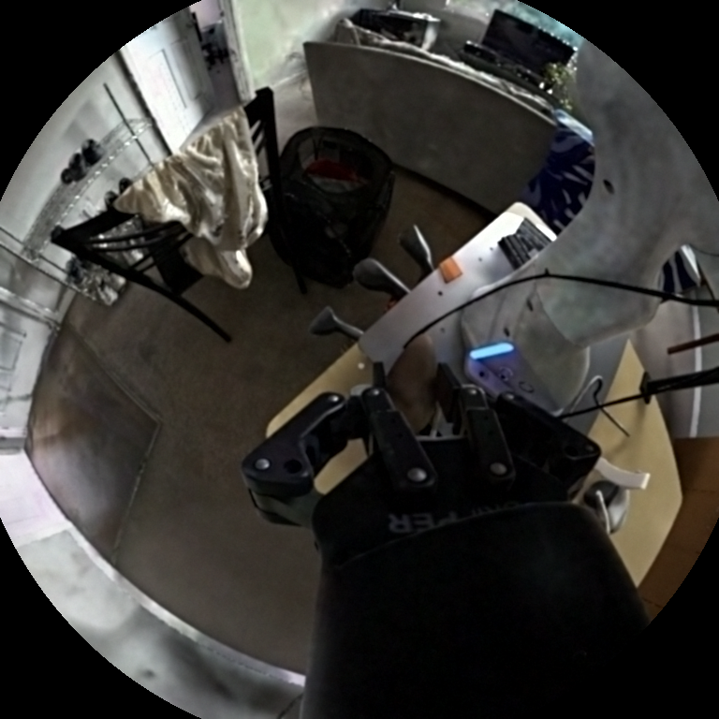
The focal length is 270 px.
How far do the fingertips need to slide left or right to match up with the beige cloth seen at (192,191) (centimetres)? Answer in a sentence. The lateral move that lines the hand up with the beige cloth seen at (192,191) is 28.5 cm to the left.
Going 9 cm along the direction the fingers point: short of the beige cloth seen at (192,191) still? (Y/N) Y
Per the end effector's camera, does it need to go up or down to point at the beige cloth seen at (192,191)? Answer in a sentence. For the jaws to point directly at the beige cloth seen at (192,191), the camera frame direction is up.
